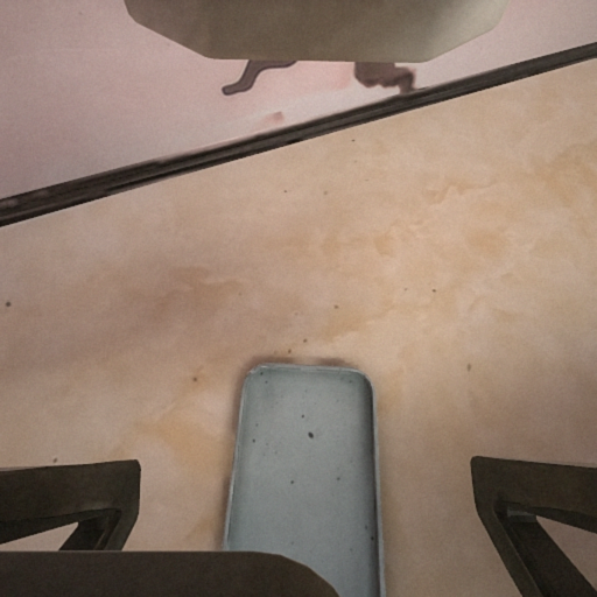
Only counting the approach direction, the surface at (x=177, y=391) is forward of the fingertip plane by 0.103 m.
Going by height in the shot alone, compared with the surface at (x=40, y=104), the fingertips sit lower.
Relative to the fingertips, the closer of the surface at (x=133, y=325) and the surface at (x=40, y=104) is the surface at (x=133, y=325).
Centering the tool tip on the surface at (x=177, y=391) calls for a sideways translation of 0.072 m left.
